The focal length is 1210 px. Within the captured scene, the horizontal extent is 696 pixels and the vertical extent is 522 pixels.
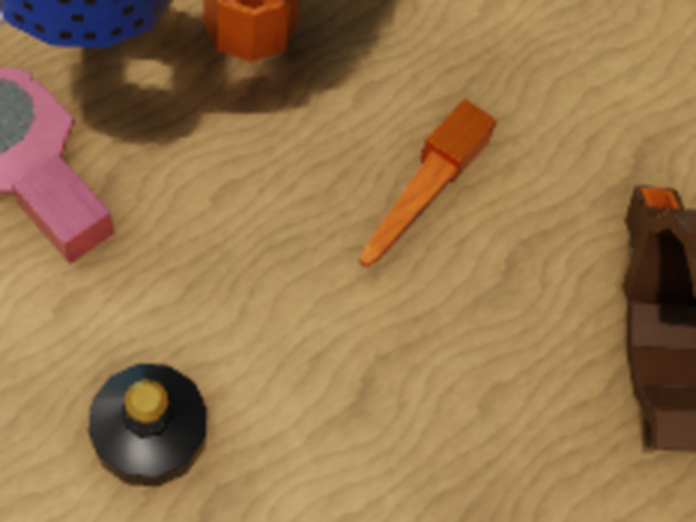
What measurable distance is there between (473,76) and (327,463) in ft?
0.498

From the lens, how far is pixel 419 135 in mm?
416

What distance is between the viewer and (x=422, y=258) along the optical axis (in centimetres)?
39.5

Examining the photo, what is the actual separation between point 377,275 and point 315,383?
4.2 centimetres

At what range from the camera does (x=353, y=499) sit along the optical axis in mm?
357

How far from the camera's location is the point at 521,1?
44.7 centimetres

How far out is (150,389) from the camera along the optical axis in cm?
33.6

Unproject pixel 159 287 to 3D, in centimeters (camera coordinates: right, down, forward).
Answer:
(-6.0, 0.9, 38.0)

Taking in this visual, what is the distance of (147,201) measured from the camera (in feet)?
1.290

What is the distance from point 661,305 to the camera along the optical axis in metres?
0.386

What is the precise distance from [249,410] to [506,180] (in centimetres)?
11.9

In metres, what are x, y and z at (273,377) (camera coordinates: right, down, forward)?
(-0.023, 0.035, 0.371)

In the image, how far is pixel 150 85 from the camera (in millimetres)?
413

